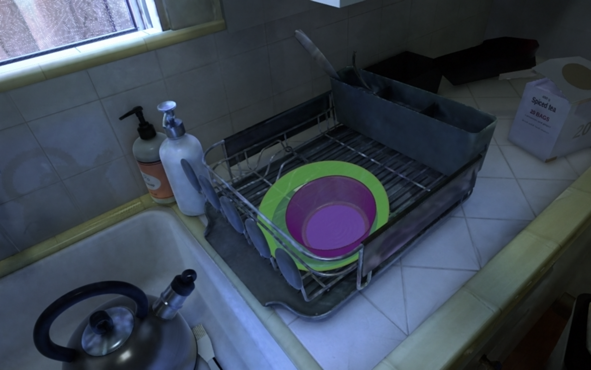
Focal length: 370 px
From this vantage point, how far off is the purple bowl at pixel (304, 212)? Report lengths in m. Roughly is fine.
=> 0.53m
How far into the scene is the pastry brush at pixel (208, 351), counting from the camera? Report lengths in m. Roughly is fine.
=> 0.63m
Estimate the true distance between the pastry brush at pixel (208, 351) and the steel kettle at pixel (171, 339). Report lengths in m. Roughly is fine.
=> 0.10m
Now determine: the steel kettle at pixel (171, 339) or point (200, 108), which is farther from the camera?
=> point (200, 108)
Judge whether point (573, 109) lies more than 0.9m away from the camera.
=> no
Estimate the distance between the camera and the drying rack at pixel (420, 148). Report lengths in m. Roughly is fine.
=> 0.61m
